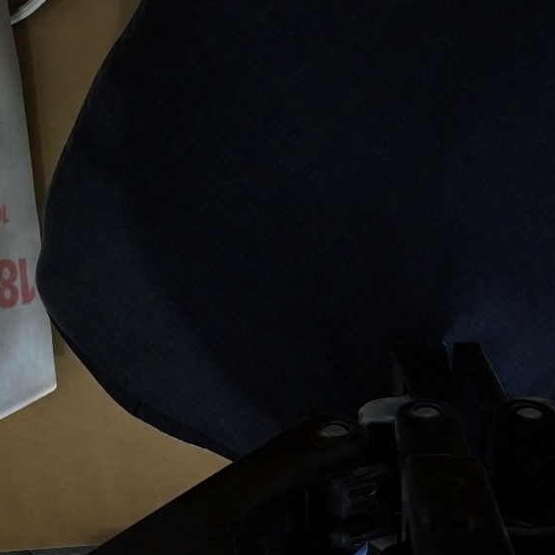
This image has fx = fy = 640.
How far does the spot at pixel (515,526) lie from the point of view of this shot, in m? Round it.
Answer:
Approx. 0.12 m
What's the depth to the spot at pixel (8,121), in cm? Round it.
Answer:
Approx. 36 cm
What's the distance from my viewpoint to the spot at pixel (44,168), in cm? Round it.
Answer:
Approx. 41 cm
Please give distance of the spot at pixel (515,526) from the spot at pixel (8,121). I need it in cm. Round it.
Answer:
Approx. 34 cm
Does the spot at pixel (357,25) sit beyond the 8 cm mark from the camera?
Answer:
Yes
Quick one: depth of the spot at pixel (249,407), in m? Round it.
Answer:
Approx. 0.20 m
